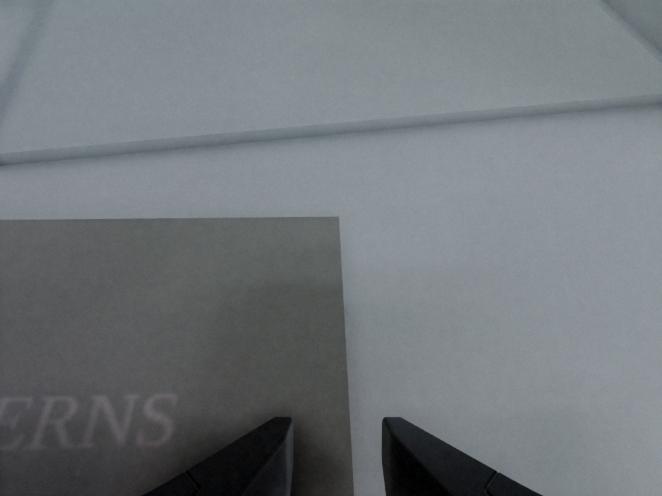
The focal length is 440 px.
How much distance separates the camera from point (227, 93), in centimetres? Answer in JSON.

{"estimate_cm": 24.6}

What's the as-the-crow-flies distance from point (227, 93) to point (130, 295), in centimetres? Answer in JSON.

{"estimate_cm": 15.0}

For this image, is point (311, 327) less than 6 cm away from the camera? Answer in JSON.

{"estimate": false}

